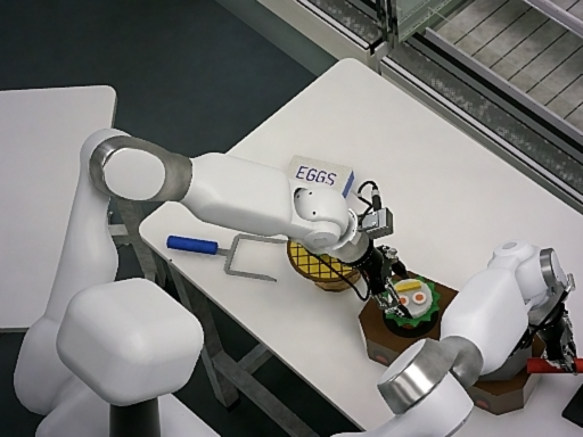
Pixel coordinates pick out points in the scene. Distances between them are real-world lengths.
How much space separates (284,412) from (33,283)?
0.635 metres

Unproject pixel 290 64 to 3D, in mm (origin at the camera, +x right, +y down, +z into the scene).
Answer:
(-2, -427, 4060)

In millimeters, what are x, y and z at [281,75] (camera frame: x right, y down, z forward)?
(-27, -394, 4040)

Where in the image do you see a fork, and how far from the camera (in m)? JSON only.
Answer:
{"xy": [197, 247], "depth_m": 2.822}

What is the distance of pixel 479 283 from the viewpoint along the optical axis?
6.926 ft

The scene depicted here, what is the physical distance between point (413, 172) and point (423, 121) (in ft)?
0.426

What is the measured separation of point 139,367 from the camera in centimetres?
180.6

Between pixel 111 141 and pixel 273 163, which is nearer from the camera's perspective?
pixel 111 141

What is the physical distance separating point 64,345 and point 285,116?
1243 millimetres

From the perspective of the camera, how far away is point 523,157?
337.5 centimetres

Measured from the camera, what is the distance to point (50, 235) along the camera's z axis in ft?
9.560

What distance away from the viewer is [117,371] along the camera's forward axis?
1807 mm

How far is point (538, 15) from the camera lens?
3647 mm

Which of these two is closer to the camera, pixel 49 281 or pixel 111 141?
pixel 111 141

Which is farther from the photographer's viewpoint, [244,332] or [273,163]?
[244,332]

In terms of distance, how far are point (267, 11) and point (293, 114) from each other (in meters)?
1.062

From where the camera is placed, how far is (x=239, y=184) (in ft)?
7.383

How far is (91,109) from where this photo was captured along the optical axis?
3.093m
